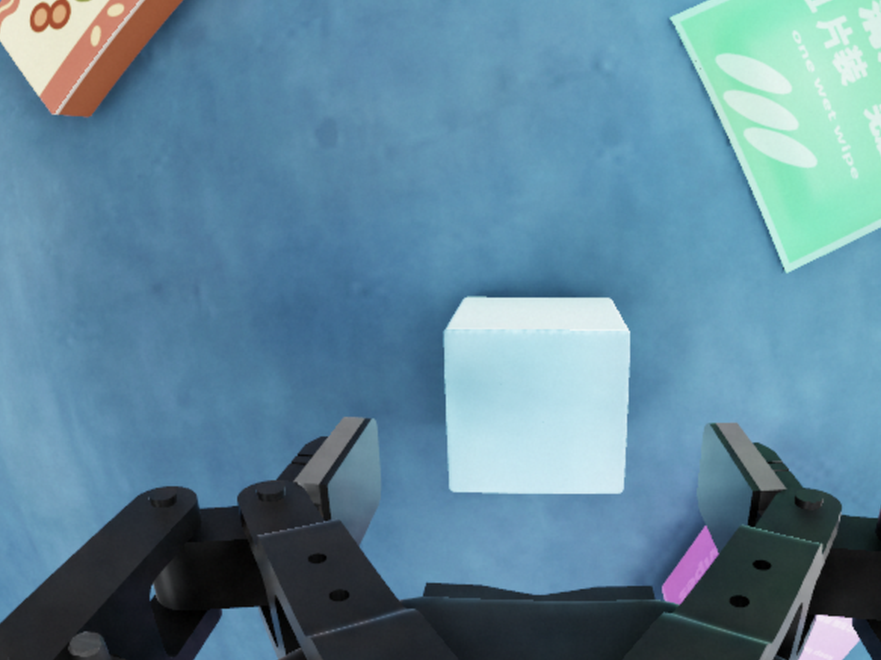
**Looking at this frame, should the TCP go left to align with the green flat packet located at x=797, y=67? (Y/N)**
N.

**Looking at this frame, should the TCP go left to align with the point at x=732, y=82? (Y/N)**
N.

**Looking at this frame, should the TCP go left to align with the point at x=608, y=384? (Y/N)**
N.

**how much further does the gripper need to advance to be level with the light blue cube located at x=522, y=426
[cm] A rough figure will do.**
Around 3 cm.

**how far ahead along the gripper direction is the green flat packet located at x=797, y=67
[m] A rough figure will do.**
Around 0.07 m.

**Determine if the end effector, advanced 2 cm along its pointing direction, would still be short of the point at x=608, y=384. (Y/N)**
Y.

